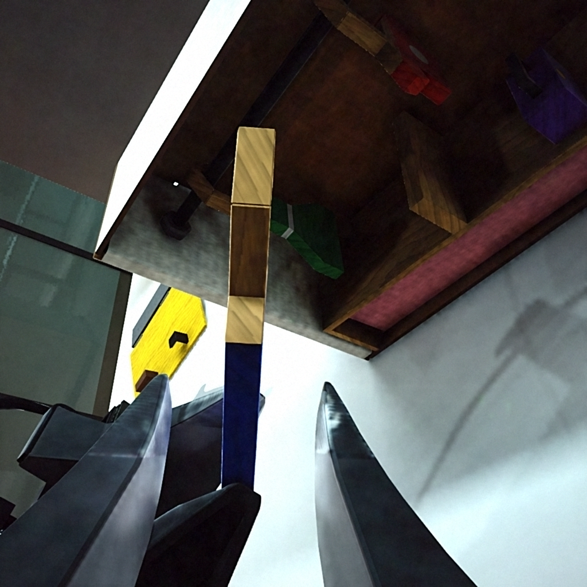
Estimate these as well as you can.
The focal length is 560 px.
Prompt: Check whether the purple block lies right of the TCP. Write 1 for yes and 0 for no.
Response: 1

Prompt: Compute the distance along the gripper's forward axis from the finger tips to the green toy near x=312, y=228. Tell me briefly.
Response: 7 inches forward.

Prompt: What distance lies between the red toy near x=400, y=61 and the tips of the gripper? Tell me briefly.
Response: I'd put it at 6 inches.

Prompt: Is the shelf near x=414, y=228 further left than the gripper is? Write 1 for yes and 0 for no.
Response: 0

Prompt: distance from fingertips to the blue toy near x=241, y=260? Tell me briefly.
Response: roughly 1 inch

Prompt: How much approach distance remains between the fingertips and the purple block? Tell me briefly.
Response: Looks like 5 inches.

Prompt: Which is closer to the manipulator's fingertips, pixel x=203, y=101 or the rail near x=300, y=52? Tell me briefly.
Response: The answer is the rail near x=300, y=52.

